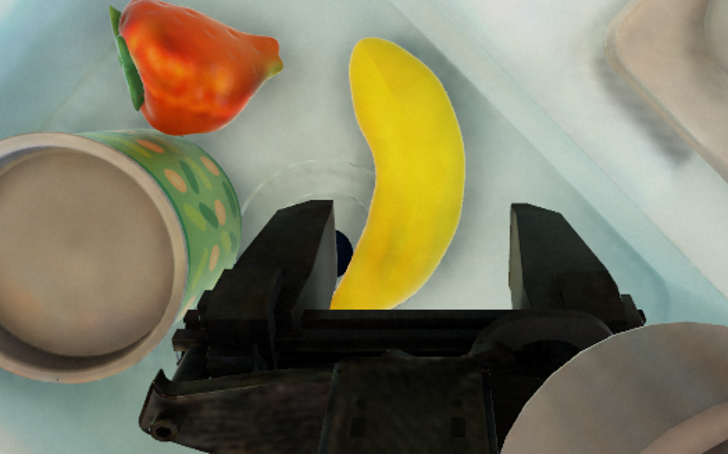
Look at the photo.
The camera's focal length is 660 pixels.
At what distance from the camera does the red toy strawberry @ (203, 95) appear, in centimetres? It's about 18 centimetres away.
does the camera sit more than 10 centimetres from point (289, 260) Yes
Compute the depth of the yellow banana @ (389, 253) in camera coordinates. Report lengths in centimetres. 20 centimetres or so.
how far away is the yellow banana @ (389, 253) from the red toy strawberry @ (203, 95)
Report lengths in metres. 0.07 metres
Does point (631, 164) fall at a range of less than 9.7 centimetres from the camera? No
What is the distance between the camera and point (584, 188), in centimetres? About 20 centimetres from the camera.
